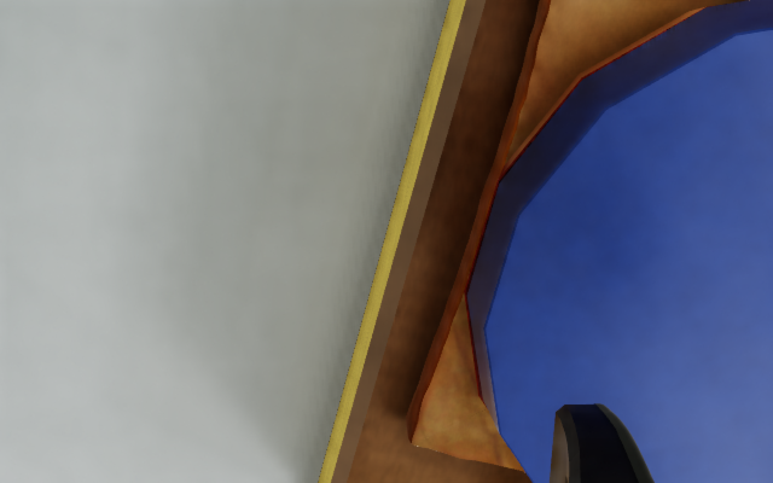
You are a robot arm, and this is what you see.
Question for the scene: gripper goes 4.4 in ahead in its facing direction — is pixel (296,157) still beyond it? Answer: no
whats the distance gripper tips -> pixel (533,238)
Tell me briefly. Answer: The Euclidean distance from the gripper fingertips to pixel (533,238) is 2 in.
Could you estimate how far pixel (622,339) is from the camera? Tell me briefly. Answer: The distance from the camera to pixel (622,339) is 6 in.
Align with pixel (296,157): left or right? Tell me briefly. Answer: To bring the tool in line with pixel (296,157), nudge it left.
